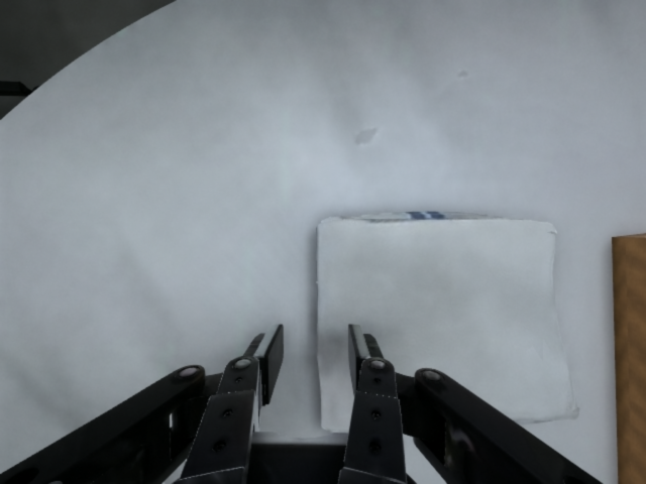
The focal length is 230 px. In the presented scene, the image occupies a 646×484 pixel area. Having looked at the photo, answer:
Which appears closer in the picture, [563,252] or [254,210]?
[254,210]

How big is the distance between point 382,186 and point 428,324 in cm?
9.6

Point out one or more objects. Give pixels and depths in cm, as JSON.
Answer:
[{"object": "wooden tray", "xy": [616, 247], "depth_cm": 19.0}]

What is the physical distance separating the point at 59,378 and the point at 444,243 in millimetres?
245

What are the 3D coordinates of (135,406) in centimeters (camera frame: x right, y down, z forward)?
(-5.4, 4.8, 6.7)

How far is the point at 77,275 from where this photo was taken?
135mm

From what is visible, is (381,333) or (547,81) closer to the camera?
(381,333)

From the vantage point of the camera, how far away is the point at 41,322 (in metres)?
0.13

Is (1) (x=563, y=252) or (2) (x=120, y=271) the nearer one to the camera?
(2) (x=120, y=271)

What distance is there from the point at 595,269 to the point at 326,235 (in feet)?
0.75

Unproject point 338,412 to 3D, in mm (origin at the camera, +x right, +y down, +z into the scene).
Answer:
(10, 107, 145)

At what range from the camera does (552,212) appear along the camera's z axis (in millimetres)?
182

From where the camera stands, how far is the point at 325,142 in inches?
6.05

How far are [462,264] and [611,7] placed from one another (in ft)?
0.80

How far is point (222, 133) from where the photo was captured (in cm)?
14.4

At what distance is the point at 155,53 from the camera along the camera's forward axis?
5.38 inches

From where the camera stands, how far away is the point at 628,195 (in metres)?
0.19

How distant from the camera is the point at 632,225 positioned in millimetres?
195
